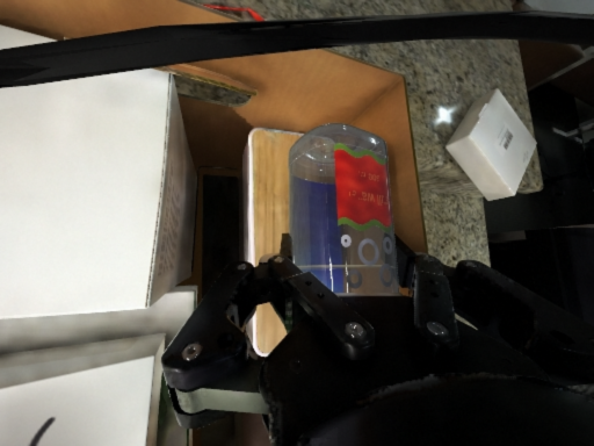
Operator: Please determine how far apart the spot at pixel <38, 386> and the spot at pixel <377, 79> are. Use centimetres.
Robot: 26
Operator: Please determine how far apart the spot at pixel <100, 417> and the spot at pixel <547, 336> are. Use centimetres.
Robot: 19
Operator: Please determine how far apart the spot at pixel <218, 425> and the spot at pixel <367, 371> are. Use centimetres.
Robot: 34
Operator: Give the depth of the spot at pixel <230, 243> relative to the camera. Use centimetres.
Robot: 29
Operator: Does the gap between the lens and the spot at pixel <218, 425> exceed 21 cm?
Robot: Yes
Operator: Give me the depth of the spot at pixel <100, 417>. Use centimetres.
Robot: 11
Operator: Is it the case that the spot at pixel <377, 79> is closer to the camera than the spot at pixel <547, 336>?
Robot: No
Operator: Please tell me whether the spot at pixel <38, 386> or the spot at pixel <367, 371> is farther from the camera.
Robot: spot at pixel <38, 386>
